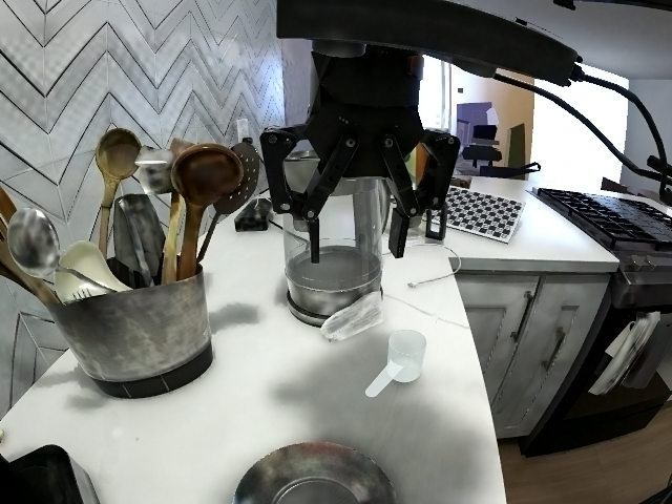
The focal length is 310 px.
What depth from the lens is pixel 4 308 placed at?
0.841ft

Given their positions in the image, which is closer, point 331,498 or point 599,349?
point 331,498

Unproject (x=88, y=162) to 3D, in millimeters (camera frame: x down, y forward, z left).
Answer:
(-159, 412, 437)

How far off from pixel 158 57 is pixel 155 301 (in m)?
0.596

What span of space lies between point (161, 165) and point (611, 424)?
1671 mm

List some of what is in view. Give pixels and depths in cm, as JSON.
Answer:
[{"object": "dark skimmer", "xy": [237, 202], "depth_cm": 34.6}, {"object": "chequered board", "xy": [477, 215], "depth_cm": 79.0}, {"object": "cast iron pan supports", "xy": [586, 215], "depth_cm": 80.4}, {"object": "steel utensil pot", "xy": [168, 329], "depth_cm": 29.9}, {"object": "little measuring cup", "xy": [411, 345], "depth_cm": 36.9}, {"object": "clear bag", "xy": [368, 313], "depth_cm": 44.9}]

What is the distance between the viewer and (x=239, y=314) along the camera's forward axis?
0.484m

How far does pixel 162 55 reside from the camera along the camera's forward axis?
1.775 ft

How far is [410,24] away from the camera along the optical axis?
0.292ft

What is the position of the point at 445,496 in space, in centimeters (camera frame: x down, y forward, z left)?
(22.2, 20.9, -10.0)

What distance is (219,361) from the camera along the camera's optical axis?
384mm

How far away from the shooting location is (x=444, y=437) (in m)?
0.270

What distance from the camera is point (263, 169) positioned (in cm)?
120.7

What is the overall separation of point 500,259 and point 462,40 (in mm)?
628

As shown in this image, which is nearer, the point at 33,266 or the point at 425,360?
the point at 33,266

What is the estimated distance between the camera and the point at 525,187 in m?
1.256

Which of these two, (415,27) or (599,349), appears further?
(599,349)

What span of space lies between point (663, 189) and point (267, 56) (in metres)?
1.370
